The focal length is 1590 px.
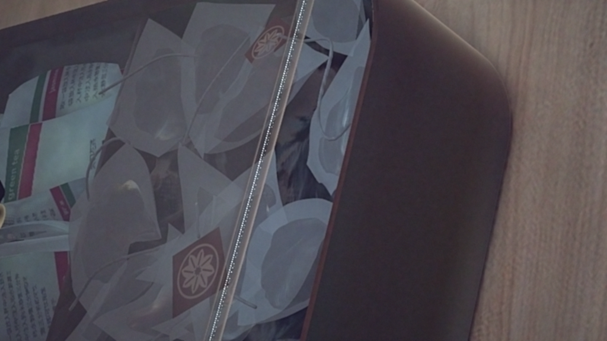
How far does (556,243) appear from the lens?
0.442 meters

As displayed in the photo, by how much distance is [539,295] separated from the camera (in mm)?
439

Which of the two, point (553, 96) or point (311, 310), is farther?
point (553, 96)

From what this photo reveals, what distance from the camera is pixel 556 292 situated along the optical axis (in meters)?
0.435

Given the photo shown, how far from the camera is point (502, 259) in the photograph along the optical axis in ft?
1.489

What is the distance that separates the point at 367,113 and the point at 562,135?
0.219ft

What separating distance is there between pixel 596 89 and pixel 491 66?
0.126 ft

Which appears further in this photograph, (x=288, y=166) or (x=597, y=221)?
(x=288, y=166)

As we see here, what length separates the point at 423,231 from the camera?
0.438m

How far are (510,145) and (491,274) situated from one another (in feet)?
0.136

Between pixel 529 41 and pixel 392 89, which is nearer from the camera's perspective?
pixel 392 89

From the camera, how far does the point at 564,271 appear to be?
0.436 m

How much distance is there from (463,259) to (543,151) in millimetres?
41

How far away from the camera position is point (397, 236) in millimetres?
430

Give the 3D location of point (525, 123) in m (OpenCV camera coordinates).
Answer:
(0.066, -0.014, 0.470)

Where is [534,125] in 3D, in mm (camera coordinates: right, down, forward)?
(68, -13, 467)

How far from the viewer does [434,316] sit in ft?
1.437
